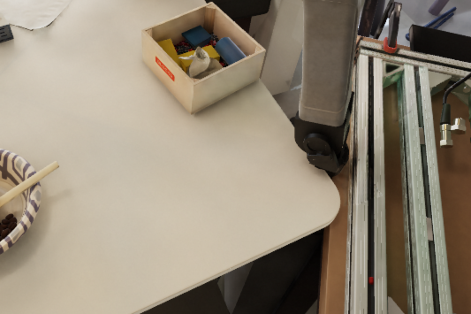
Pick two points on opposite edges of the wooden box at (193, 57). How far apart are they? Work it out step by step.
Physical span: about 15.0 cm
Endpoints: (157, 77), (244, 31)
Apparent span = sqrt((244 - 157)^2 + (77 - 31)^2) = 98 px
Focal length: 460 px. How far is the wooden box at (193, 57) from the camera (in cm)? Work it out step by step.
Depth = focal length * physical span / apparent span = 460 * 15.0 / 98 = 70.4 cm
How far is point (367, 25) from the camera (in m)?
1.62
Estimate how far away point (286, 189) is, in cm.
61.1
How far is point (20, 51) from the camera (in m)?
0.71
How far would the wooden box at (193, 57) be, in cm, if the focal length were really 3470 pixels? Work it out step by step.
Depth = focal length * physical span / apparent span = 3470 * 15.0 / 98 = 531.1 cm
